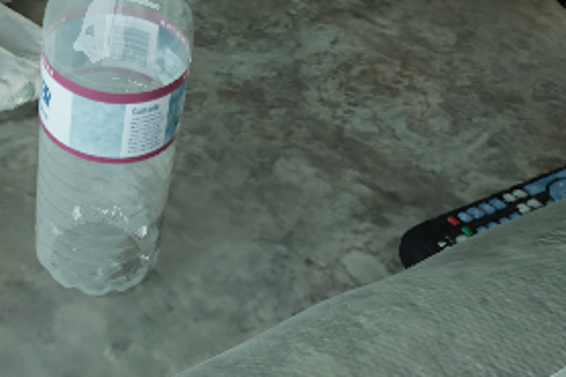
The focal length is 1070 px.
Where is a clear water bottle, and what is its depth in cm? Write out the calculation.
Pixel: (123, 166)
Edge pixels: (41, 120), (179, 133)
Span in the image = √((179 - 41)² + (133 - 120)²) = 139 px
Real span ≈ 6.1 cm
Depth = focal length × real span / span in the image = 1070 × 6.1 / 139 = 47.0 cm
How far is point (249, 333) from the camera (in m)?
0.522
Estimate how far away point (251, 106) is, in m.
0.661
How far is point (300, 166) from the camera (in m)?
0.622
